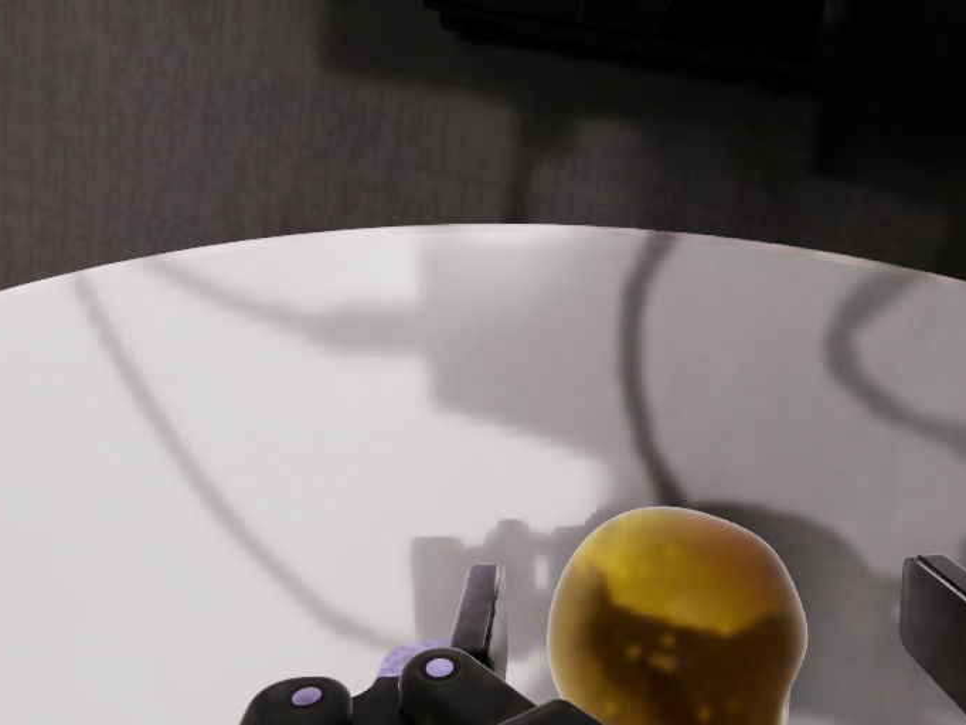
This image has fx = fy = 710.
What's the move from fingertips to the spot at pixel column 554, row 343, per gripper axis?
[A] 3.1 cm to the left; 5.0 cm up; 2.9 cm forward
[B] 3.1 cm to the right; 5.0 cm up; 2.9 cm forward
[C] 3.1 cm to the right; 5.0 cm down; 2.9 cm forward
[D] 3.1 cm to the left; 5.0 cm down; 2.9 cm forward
A
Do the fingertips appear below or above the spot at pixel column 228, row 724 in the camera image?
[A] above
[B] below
A
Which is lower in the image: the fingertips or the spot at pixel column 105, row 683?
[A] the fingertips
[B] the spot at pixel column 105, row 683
B
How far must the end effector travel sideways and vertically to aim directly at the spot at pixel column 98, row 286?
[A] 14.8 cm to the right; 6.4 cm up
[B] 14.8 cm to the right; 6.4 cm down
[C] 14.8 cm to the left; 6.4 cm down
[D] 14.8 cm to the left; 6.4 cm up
D
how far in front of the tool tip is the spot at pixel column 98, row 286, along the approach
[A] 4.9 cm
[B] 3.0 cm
B
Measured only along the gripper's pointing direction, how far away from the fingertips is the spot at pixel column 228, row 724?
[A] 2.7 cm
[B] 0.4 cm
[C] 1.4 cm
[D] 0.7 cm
A
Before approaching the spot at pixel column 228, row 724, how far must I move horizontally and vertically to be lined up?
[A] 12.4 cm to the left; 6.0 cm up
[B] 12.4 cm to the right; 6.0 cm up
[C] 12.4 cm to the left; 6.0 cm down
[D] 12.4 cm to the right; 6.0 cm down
C
